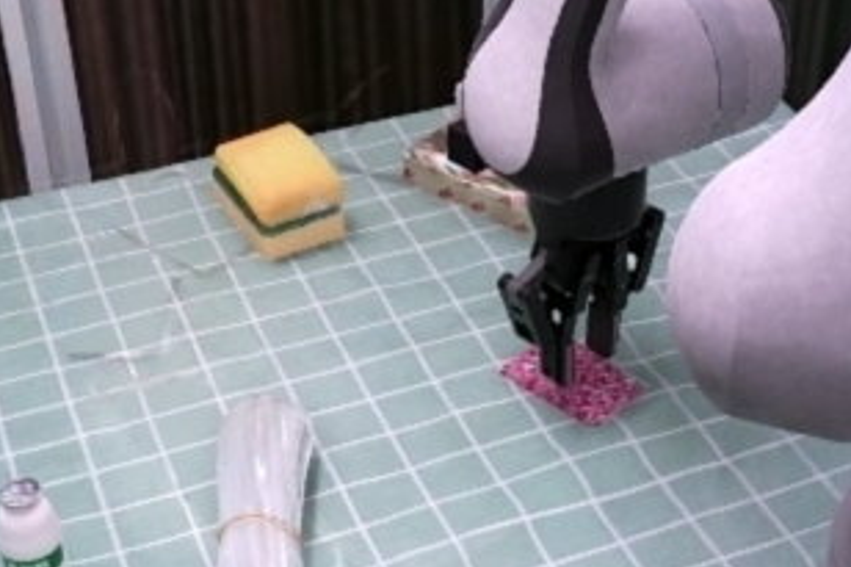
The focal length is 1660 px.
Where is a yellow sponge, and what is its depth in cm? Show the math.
Position in the image: (285, 192)
Endpoints: (234, 189), (325, 159)
Span in the image = sqrt((325 - 234)^2 + (189 - 159)^2) = 96 px
Actual span: about 7.3 cm
Distance from the camera = focal length * actual span / span in the image = 1660 * 7.3 / 96 = 126.2 cm
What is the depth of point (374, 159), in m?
1.36
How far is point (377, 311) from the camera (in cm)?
120.1
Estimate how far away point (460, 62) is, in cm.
171.2
